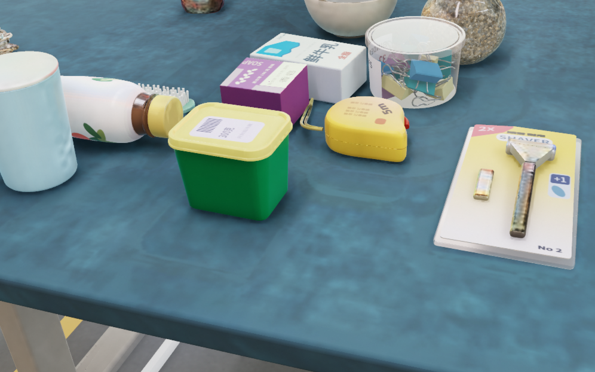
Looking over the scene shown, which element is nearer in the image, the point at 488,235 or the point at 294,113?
the point at 488,235

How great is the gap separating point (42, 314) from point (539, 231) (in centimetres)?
92.0

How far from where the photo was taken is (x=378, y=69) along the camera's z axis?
728mm

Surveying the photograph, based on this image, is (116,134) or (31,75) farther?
(116,134)

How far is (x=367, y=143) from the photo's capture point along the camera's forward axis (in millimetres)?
646

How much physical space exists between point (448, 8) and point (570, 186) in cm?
27.6

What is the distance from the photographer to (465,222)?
1.828 feet

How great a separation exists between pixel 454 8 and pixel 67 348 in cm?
90.6

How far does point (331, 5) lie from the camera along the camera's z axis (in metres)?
0.843

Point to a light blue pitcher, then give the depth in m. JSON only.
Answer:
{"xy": [30, 164], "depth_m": 0.626}

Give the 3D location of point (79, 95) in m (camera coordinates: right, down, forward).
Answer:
(-0.200, -0.083, 0.678)

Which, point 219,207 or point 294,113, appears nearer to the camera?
point 219,207

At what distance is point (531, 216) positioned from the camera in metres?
0.559

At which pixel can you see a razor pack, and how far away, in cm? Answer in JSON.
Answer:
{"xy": [502, 209], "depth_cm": 56.9}

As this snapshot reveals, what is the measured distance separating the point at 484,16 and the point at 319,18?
19.6cm

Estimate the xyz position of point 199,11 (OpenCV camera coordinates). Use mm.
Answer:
(-133, -236, 997)

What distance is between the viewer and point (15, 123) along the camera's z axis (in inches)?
23.68

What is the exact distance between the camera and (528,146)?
2.038ft

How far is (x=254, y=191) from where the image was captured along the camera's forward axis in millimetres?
567

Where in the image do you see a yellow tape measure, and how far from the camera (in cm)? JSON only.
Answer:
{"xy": [367, 119], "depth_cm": 65.4}
